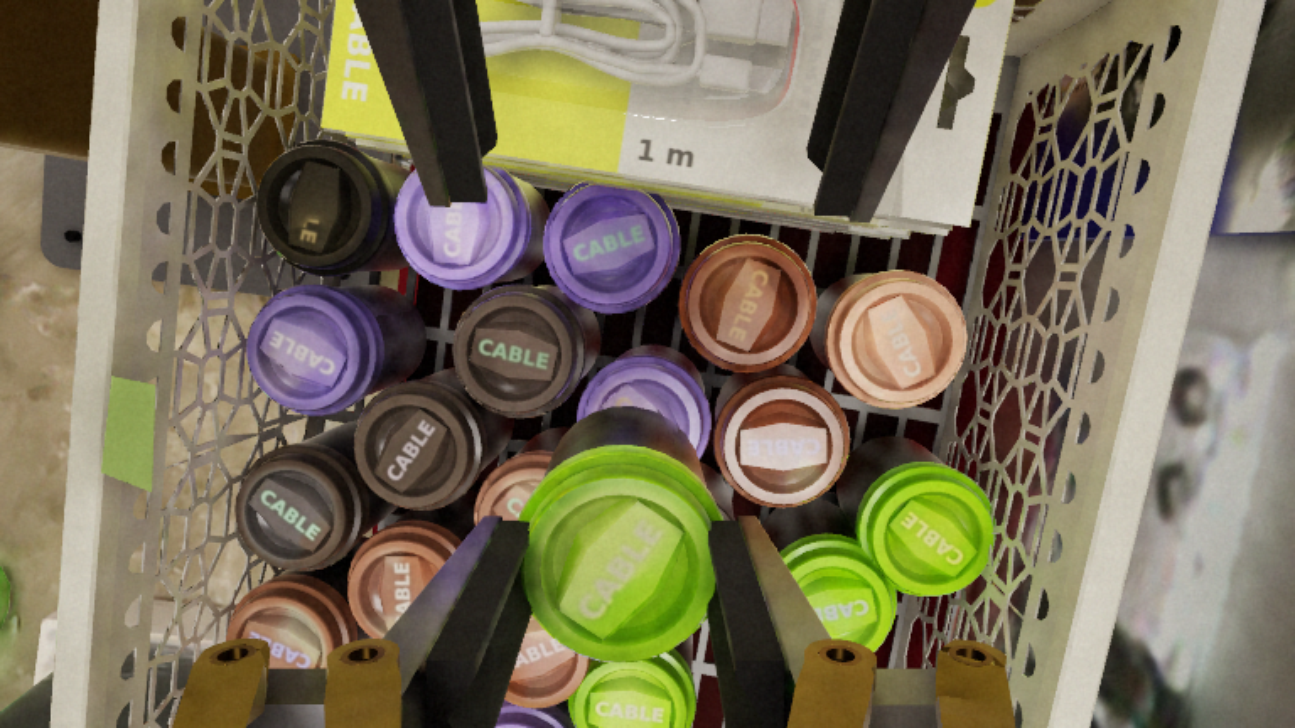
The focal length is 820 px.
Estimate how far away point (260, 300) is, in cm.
114.1
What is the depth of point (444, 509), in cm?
35.5
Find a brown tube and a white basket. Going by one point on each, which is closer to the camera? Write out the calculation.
Brown tube: at (730, 290), depth ~ 29.9 cm
White basket: at (1221, 59), depth ~ 21.7 cm
Compare the depths: 21.7 < 29.9
Answer: white basket
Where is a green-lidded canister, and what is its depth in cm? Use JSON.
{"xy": [643, 597], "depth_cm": 18.7}
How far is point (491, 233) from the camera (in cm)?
30.7
